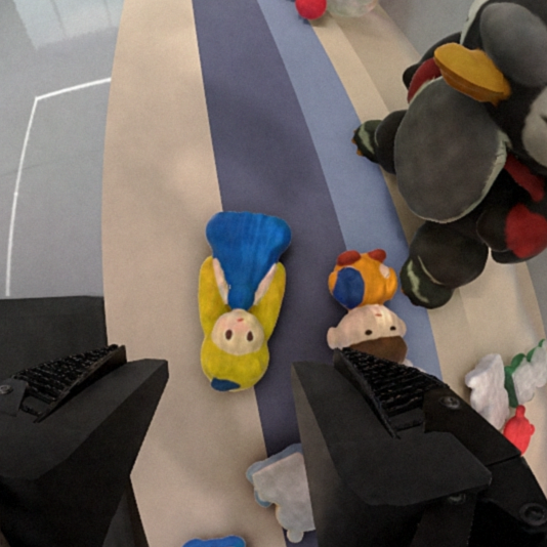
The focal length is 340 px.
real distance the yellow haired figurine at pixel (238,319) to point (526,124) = 15.6 cm
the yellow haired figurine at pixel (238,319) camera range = 16.6 cm
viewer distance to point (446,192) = 14.6 cm
